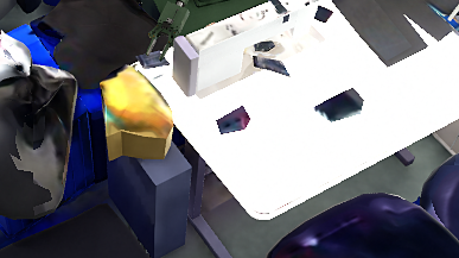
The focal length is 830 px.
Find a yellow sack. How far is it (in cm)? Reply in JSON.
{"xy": [139, 118], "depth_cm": 303.5}
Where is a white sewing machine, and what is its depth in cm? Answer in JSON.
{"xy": [196, 64], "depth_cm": 299.1}
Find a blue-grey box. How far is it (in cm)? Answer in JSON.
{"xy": [163, 190], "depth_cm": 310.0}
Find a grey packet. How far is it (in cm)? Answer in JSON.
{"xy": [148, 60], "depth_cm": 322.9}
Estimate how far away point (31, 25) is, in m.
3.635
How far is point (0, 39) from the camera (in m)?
3.320
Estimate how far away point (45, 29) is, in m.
3.575
